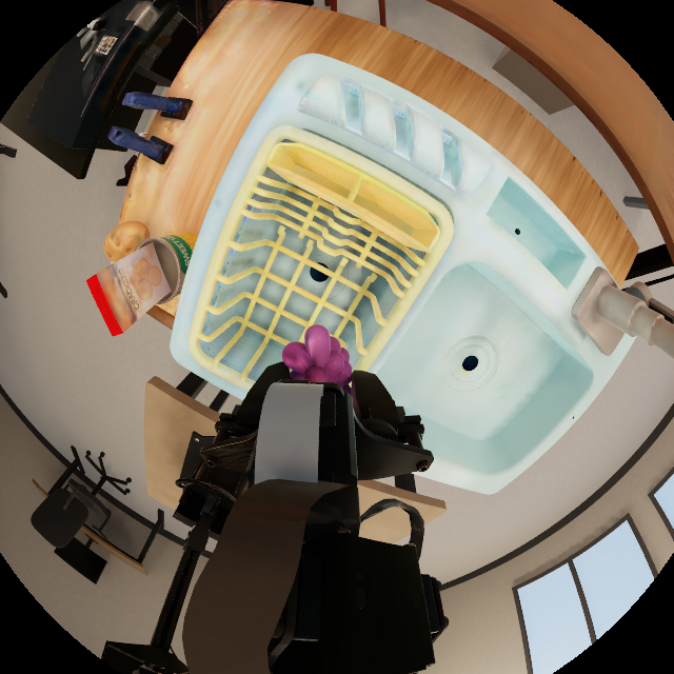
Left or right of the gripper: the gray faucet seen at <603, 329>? right
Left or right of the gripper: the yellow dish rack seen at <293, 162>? left
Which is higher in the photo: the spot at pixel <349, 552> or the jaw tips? the jaw tips
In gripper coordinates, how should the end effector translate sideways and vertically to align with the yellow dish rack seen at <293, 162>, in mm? 20mm to the left and 134mm up
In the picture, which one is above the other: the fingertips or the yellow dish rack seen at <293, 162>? the yellow dish rack seen at <293, 162>
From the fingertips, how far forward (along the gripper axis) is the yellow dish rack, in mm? about 59mm
